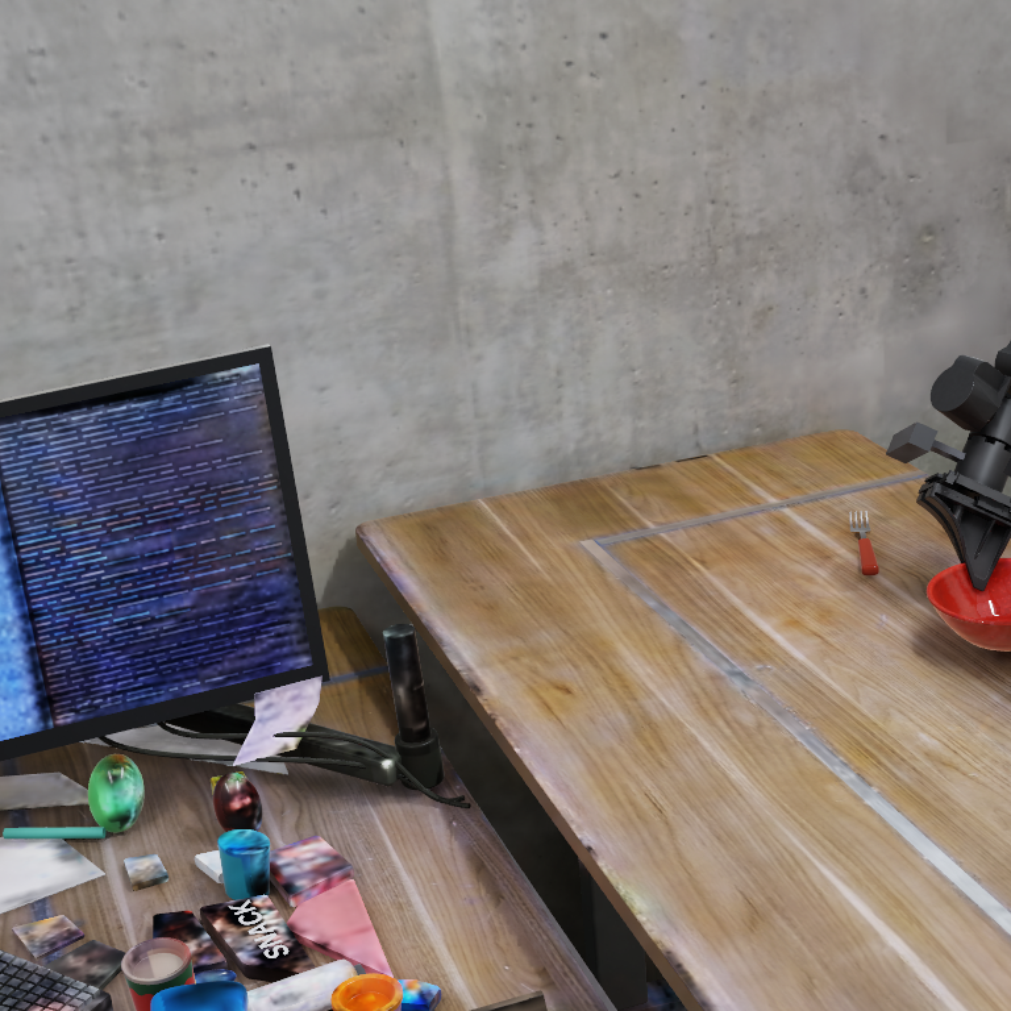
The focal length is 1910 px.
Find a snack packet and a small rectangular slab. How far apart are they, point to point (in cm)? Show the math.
Snack packet: pixel (246, 923), depth ≈ 186.4 cm
Small rectangular slab: pixel (30, 933), depth ≈ 190.2 cm
Difference across the image ≈ 22.1 cm
Depth difference = 190.2 - 186.4 = 3.8 cm
Total distance = √(difference across the image² + depth difference²) = √(22.1² + 3.8²) = 22.4 cm
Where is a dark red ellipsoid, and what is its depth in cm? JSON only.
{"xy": [240, 807], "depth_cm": 201.9}
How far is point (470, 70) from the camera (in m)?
2.43
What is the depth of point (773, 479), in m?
2.58
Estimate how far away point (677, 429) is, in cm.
266.7
